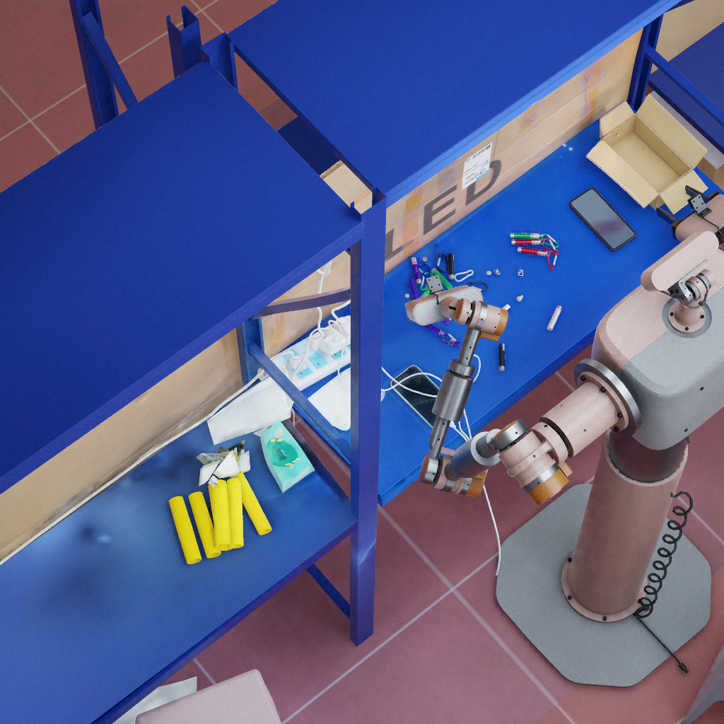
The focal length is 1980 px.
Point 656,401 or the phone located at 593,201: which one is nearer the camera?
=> Point 656,401.
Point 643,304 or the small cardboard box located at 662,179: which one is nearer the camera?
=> Point 643,304.
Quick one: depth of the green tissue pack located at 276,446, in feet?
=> 13.6 ft.
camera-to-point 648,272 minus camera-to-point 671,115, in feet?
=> -3.0 ft.
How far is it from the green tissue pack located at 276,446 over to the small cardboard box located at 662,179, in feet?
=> 3.6 ft.
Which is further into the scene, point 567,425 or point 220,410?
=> Point 220,410.
